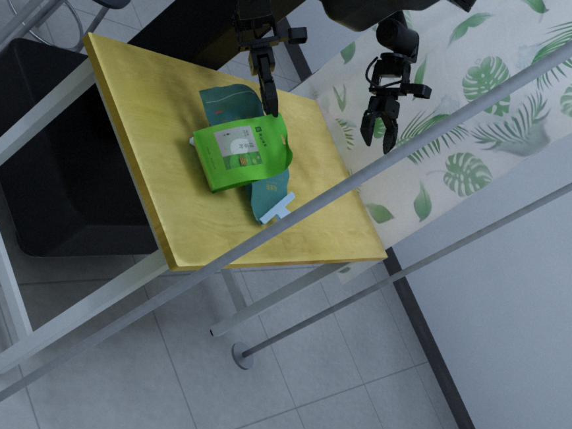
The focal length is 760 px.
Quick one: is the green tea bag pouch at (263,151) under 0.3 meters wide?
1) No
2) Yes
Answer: 2) Yes
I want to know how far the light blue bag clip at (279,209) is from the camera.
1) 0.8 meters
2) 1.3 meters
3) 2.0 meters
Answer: 3) 2.0 meters
